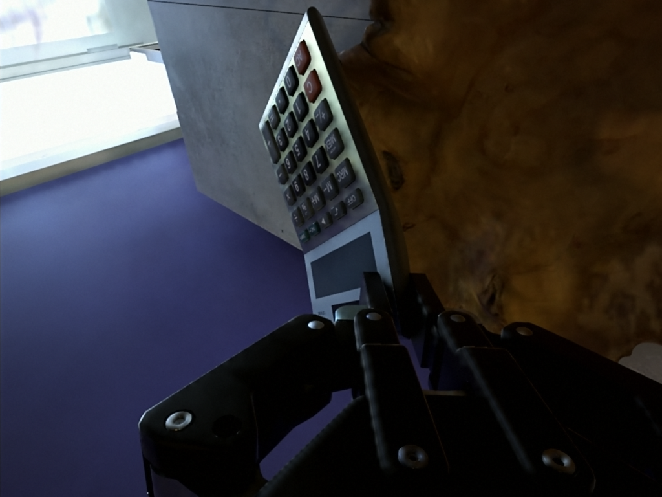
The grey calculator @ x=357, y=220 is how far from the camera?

around 7.0 inches

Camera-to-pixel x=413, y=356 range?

around 13.7 inches

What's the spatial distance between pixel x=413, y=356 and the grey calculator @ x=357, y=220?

around 8.3 inches

